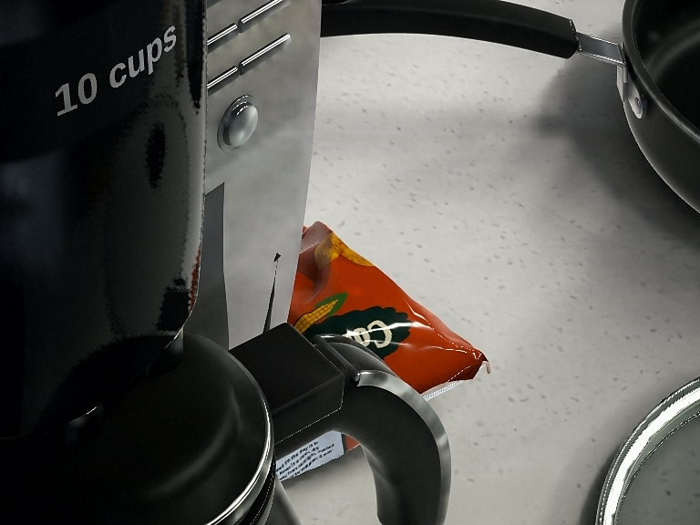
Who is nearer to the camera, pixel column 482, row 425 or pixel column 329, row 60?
Pixel column 482, row 425.

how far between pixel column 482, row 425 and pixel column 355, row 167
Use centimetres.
19.0 centimetres.

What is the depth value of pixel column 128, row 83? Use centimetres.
34.0 centimetres.

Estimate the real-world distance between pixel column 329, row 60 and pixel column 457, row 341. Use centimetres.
28.0 centimetres.

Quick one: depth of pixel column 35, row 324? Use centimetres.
36.1 centimetres.

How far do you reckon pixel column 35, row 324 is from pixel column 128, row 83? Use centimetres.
6.1 centimetres.

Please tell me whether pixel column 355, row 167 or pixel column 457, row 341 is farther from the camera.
Pixel column 355, row 167.

